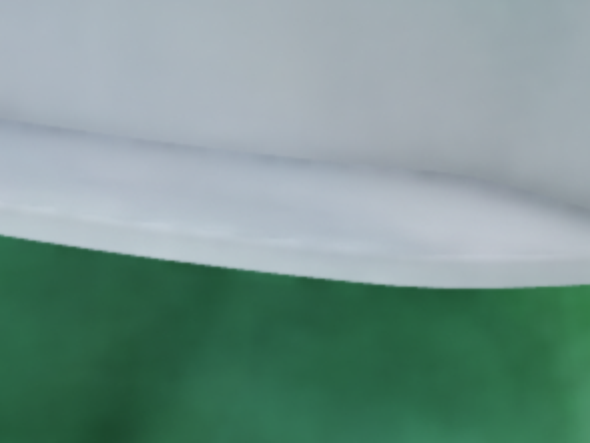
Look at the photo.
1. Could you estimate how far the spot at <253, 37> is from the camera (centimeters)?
Maybe 13.4 centimetres.
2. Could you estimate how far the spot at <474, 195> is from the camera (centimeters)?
Maybe 14.3 centimetres.
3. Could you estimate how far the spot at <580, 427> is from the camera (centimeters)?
Maybe 22.0 centimetres.
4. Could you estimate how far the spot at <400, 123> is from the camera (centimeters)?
Maybe 14.0 centimetres.
